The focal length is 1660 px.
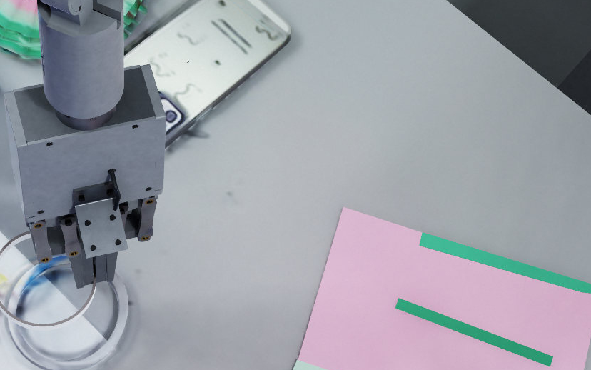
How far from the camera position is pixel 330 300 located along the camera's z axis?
1.254 m

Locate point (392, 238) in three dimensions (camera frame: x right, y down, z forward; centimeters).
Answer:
(7.4, 4.1, 128.0)

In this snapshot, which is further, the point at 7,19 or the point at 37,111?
the point at 7,19

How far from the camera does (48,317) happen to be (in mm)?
1222

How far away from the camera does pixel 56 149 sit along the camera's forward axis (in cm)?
98.8

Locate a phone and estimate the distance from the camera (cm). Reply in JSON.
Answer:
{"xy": [218, 56], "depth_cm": 131.2}

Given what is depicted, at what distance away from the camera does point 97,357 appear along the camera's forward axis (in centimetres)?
120.5

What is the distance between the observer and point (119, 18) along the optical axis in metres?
0.907

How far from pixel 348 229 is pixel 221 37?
0.185 meters

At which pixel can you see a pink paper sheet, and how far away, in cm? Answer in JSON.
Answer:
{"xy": [496, 291], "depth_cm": 127.3}

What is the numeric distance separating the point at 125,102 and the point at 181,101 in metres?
0.300

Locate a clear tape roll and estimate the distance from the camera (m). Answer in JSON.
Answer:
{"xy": [120, 290], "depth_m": 1.227}

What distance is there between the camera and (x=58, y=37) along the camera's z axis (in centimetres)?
89.7

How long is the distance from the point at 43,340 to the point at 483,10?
1.161 m

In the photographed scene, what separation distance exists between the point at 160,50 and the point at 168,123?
0.065 metres

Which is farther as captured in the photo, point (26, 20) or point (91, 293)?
point (26, 20)

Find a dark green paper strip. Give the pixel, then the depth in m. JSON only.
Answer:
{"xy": [460, 325], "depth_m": 1.257}

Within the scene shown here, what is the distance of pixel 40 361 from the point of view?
1.199m

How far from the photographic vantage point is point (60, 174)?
1.014m

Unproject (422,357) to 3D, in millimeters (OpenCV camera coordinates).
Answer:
(95, 129, 1245)
